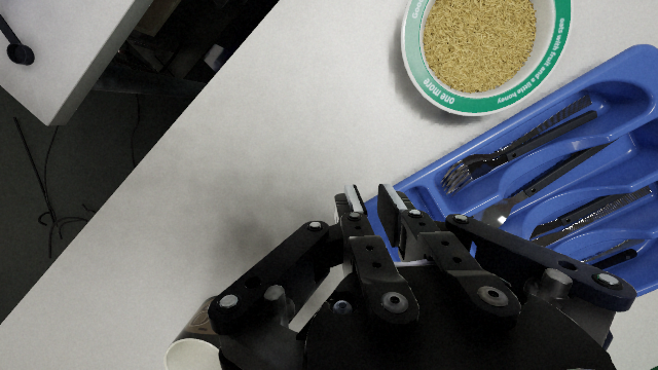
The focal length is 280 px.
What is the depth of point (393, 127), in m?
0.354
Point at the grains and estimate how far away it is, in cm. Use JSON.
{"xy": [438, 51], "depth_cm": 29.5}
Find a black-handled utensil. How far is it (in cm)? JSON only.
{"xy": [624, 257], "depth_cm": 36.6}
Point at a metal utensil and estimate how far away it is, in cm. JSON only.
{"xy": [626, 245], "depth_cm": 36.6}
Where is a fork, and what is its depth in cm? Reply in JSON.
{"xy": [483, 167], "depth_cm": 34.9}
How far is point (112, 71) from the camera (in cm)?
44.9
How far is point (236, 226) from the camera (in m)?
0.405
